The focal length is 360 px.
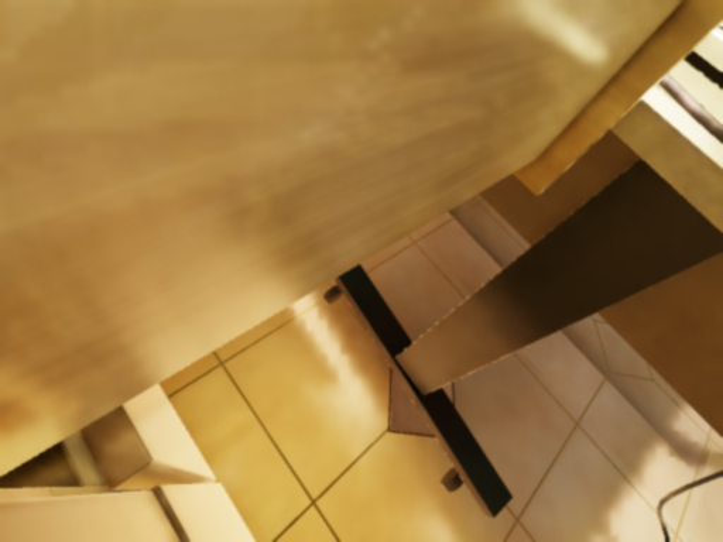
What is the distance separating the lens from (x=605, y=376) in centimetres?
113.5

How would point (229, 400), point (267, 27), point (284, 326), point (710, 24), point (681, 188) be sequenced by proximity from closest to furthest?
point (267, 27) → point (710, 24) → point (681, 188) → point (229, 400) → point (284, 326)

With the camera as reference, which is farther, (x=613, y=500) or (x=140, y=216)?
(x=613, y=500)

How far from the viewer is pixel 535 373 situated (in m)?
1.06

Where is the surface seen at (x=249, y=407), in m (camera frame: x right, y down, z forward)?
(-0.250, 0.304, 0.798)

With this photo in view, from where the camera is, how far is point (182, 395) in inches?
30.41

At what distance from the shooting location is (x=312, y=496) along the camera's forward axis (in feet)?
2.46

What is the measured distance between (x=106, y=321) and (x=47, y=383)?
0.087ft

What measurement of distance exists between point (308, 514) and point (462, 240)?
920 millimetres

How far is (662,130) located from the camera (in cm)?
27.8

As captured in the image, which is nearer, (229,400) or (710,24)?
(710,24)

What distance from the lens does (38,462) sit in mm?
135

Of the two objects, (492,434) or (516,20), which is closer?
(516,20)

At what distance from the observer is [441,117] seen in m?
0.12

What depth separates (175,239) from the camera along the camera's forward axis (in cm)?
8.4

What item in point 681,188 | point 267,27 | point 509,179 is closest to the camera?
point 267,27

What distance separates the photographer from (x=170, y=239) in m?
0.08

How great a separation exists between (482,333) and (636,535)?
32.89 inches

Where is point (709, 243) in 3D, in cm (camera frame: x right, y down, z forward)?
(29.9, -2.4, 30.8)

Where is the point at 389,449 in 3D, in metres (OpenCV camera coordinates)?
(0.065, 0.419, 0.839)

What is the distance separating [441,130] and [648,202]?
11.99 inches

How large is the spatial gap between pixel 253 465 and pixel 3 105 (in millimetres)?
843

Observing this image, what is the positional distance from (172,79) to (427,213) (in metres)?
0.18
